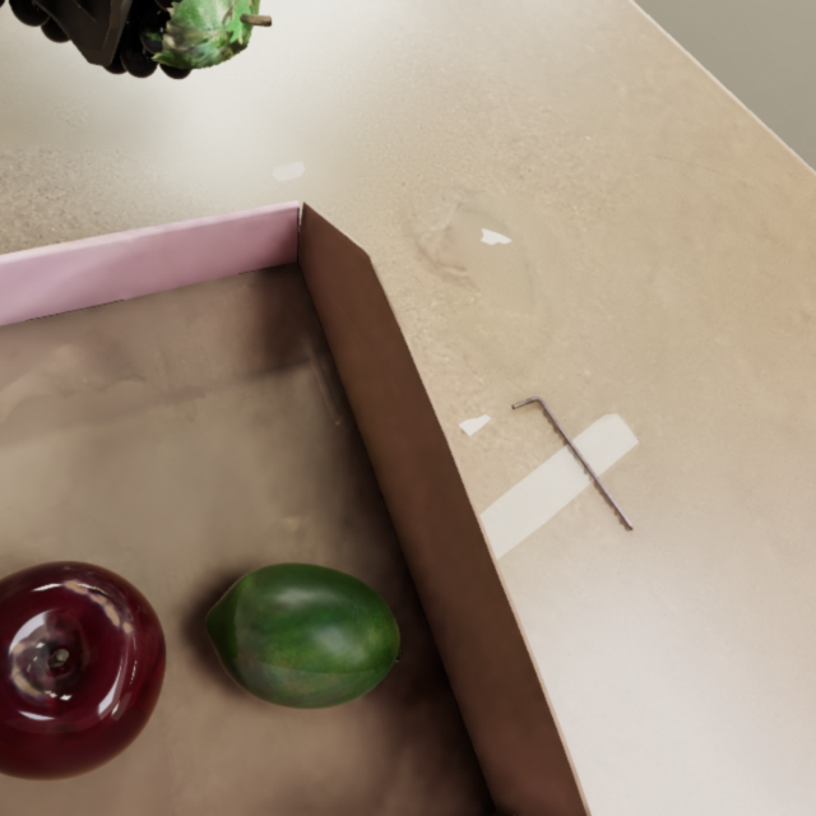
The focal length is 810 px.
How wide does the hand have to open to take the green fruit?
That'd be about 7.0 cm.
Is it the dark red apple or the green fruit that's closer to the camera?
The dark red apple, I think.
